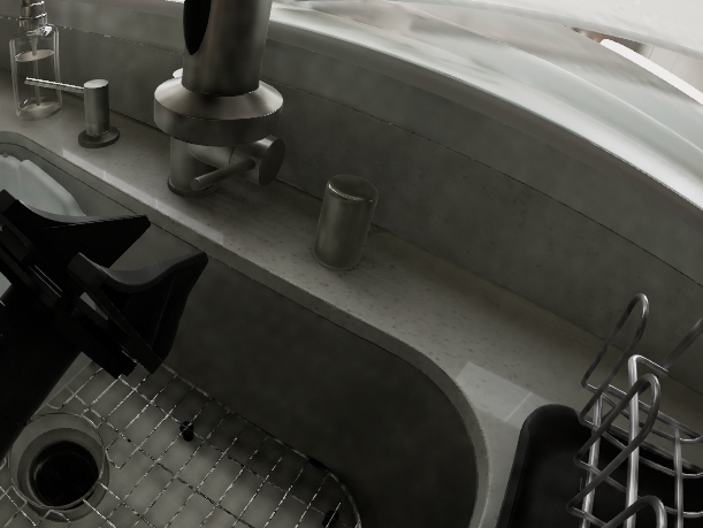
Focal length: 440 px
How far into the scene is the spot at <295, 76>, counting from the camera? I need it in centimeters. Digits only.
38.7
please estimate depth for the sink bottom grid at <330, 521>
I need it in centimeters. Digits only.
40.0
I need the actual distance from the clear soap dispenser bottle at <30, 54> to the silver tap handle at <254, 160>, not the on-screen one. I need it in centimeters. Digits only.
36.9
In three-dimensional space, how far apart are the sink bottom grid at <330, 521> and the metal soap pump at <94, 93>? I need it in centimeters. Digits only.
52.5
